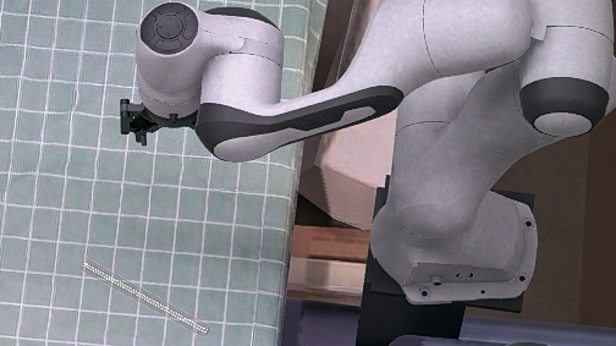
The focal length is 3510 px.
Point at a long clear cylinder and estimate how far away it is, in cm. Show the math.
Location: (95, 273)
Edges: (81, 263), (210, 333)
Size in pixels = √((210 - 81)² + (333 - 263)²) = 147 px
Real size ≈ 19.8 cm
Distance = focal length × real size / size in pixels = 3510 × 19.8 / 147 = 472.8 cm
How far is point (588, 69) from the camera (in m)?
4.075
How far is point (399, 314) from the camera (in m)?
4.804
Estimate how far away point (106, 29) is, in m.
4.850
